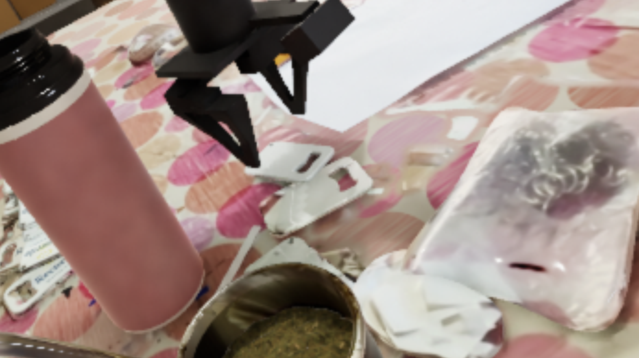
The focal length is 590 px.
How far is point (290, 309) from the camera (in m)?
0.268
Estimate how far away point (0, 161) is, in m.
0.330
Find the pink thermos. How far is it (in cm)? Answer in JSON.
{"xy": [115, 207], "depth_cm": 35.4}
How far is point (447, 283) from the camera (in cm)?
32.0
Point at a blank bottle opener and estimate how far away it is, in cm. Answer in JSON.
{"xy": [283, 165], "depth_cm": 48.6}
